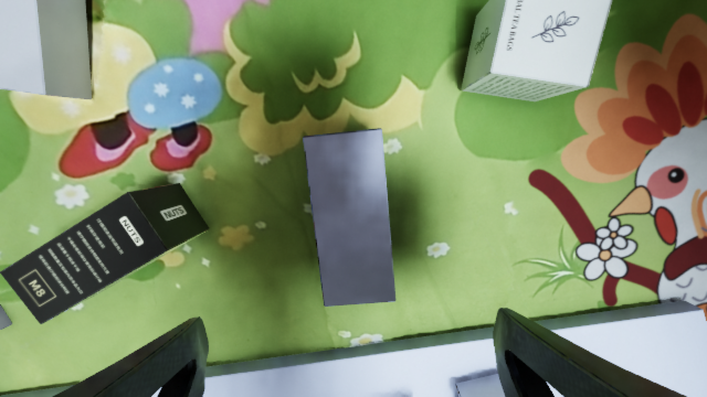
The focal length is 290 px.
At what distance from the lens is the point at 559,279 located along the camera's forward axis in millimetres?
178

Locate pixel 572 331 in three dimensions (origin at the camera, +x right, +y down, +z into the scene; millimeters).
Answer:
(127, 77, 170)

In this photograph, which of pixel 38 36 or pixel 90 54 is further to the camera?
pixel 90 54

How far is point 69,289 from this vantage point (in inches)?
5.82

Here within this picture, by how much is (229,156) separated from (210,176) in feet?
0.057

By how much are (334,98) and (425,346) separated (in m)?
0.156

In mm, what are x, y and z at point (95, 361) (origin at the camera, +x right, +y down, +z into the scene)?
(-176, 111, 201)

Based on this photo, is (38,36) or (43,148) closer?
(38,36)

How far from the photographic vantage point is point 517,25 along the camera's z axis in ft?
0.389

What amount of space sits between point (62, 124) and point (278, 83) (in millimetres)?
133

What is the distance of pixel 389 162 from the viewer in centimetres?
17.0

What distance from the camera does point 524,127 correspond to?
0.536 ft

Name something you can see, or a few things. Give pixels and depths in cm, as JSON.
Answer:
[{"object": "white box", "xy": [355, 261], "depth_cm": 13.8}, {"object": "black box", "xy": [62, 264], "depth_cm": 14.6}]

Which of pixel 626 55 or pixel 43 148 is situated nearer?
pixel 626 55

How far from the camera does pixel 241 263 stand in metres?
0.184

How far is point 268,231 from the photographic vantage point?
0.180 m

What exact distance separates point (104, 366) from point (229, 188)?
157 mm

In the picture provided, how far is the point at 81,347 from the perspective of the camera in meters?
0.199
